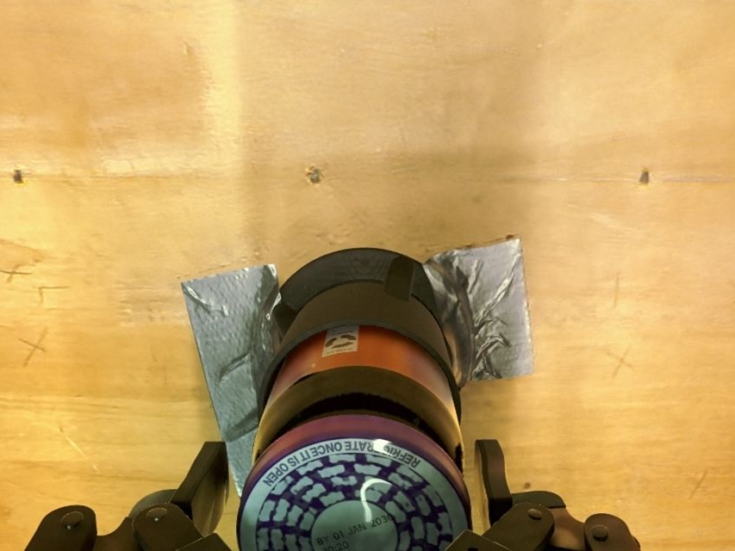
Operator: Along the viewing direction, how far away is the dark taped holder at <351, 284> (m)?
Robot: Around 0.267 metres.
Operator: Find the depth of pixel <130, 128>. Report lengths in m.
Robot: Around 0.263 metres.
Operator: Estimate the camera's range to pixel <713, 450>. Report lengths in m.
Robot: Around 0.299 metres.
